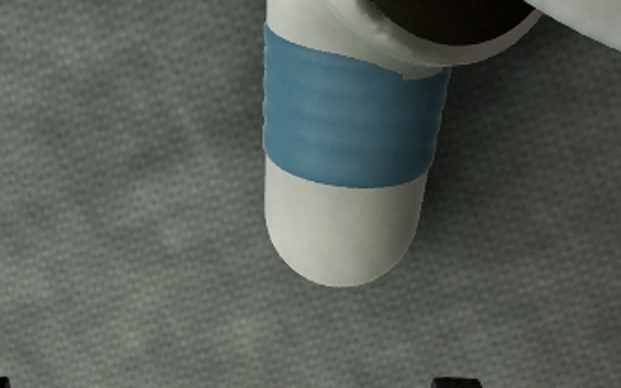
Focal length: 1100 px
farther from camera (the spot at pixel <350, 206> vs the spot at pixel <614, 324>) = the spot at pixel <614, 324>
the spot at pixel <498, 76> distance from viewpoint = 0.24 m
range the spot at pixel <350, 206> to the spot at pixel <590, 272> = 0.07 m
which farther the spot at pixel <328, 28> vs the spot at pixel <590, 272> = the spot at pixel <590, 272>
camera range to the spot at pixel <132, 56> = 0.24 m
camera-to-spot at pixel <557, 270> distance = 0.25 m
